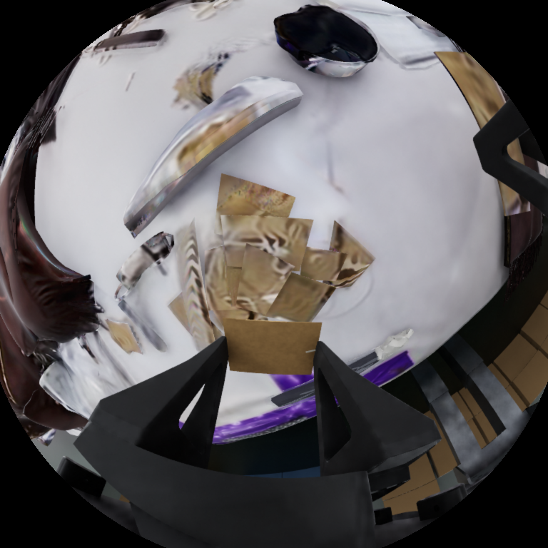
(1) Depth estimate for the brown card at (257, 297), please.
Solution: 7.2 in or so.
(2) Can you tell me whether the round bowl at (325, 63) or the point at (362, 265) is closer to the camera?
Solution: Closer: the round bowl at (325, 63)
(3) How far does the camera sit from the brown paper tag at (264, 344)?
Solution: It's 4.1 in away.
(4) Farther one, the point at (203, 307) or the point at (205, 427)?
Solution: It would be the point at (203, 307).
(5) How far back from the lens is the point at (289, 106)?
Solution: It's roughly 4.7 in from the lens.
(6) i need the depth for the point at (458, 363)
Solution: 10.2 in or so.
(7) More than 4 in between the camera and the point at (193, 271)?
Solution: Yep
